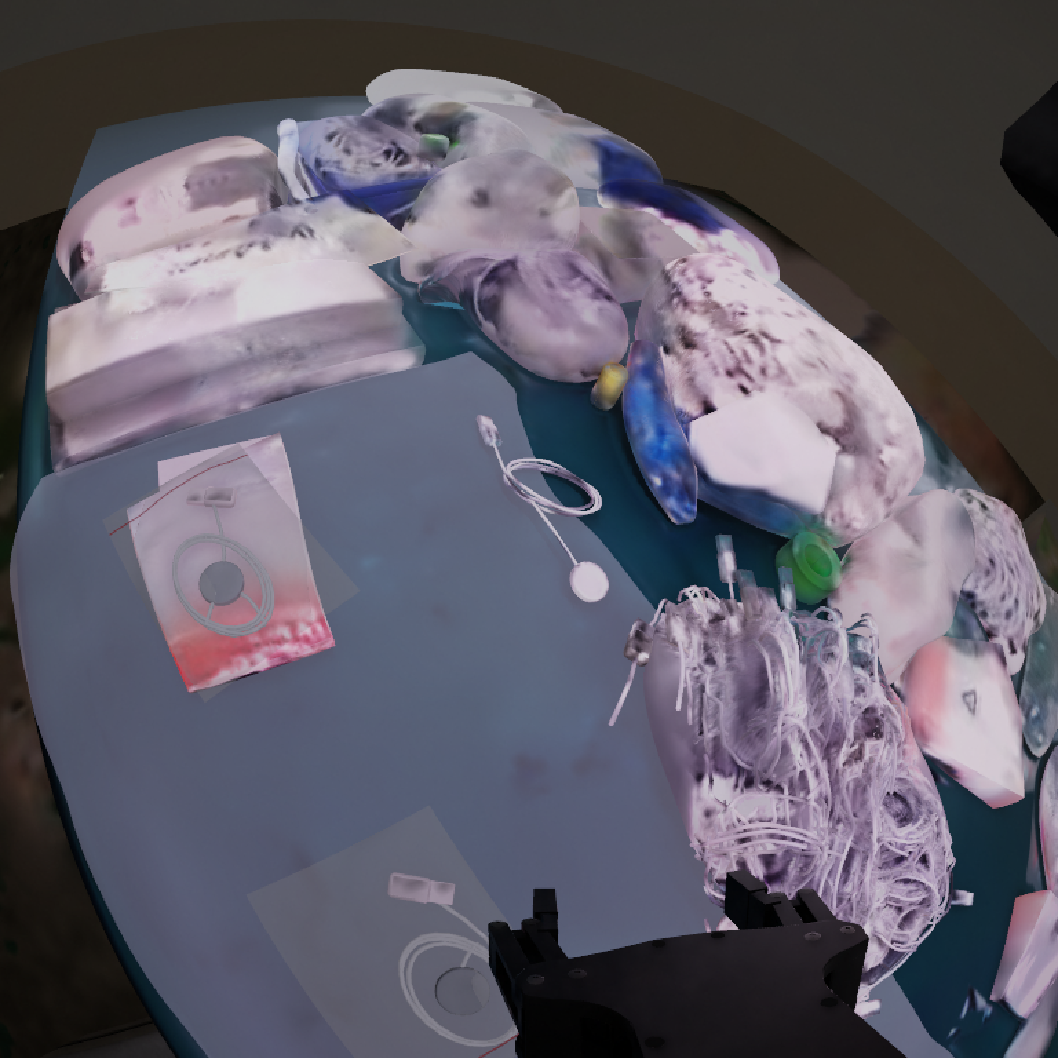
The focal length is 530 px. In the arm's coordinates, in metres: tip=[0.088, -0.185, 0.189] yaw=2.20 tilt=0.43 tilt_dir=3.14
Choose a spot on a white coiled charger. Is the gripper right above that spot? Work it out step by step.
White coiled charger: pixel (594, 577)
Spot straight below the gripper: (541, 892)
Gap right in the image ~ 0.036 m
Gap up in the image ~ 0.201 m
Image right, in the arm's axes = (cos(yaw), sin(yaw)) = (cos(2.20), sin(2.20)) = (-0.589, 0.808)
Image up, in the arm's axes = (-sin(yaw), cos(yaw)) = (-0.808, -0.589)
Move = gap right * image right + gap up * image up = 0.036 * (-0.589, 0.808) + 0.201 * (-0.808, -0.589) = (-0.184, -0.089) m
Target = tip + move = (0.088, -0.185) + (-0.184, -0.089) = (-0.096, -0.274) m
Length of the move = sqrt((-0.184)**2 + (-0.089)**2) = 0.204 m
Lined up (within 0.02 m)? 0.204 >= 0.02, so no
